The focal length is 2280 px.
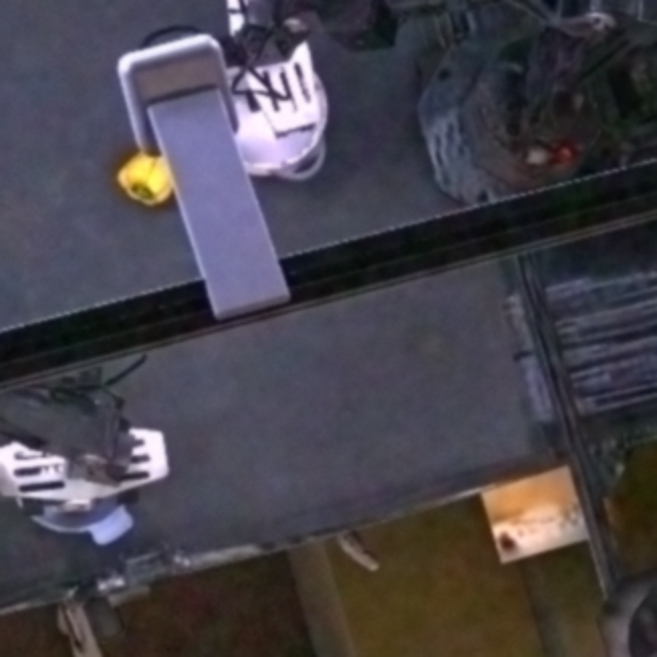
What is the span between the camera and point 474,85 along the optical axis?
7.158 ft

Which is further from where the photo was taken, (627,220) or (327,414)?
(327,414)

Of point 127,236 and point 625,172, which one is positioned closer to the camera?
point 625,172

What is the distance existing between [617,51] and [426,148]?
1.122 feet

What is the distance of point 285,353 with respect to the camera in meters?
2.21

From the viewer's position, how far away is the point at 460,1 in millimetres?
1875

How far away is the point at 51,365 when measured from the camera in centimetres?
88.0

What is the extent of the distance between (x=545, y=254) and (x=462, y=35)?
0.23 meters

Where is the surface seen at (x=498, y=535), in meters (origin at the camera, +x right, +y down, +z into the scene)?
(0.182, 0.221, 2.436)

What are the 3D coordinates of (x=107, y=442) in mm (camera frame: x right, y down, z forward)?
(-184, 95, 1897)

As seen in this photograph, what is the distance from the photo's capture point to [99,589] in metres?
2.15

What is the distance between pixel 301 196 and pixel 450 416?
25.9cm

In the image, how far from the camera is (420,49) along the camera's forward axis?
2281mm

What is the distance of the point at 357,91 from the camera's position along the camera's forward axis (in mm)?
2266

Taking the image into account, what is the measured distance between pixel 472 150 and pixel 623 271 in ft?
0.64

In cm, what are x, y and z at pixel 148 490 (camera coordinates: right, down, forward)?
(-17.2, 15.4, 216.8)

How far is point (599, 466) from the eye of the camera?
221.7 centimetres

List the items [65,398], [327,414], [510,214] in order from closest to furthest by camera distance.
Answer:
[510,214], [65,398], [327,414]

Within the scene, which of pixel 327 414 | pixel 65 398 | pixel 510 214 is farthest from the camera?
pixel 327 414

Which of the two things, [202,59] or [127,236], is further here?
[127,236]

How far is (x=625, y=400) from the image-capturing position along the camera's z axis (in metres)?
2.23

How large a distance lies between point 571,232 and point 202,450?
1295 millimetres

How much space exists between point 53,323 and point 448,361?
135.8 cm
